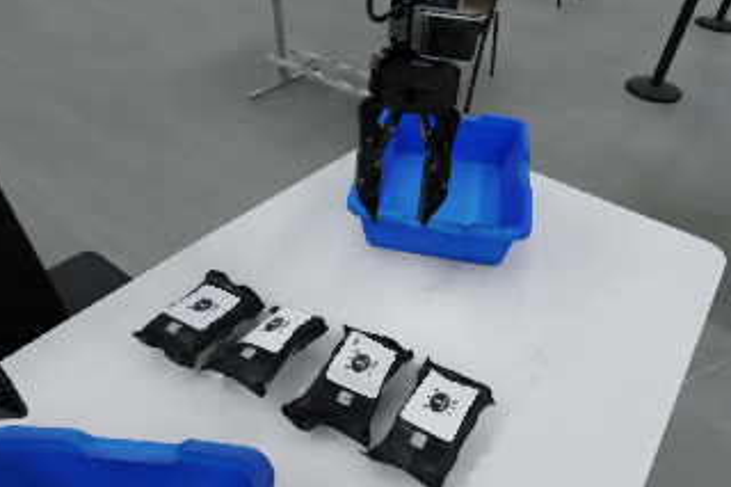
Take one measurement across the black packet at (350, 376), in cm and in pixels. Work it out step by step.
True size ~ 10.5 cm
Opposite edges: (326, 425), (371, 334)
Size in the image = sqrt((371 - 326)**2 + (425 - 334)**2) = 102 px
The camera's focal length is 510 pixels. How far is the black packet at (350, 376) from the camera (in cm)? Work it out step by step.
Distance from the camera = focal length * true size / size in the image = 510 * 10.5 / 102 = 52.5 cm
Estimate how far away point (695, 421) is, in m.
1.456
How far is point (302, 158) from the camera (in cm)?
226.5
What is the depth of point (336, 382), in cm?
51.5
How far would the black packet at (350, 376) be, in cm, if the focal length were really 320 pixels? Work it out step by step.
Distance from the camera = focal length * true size / size in the image = 320 * 10.5 / 102 = 32.9 cm
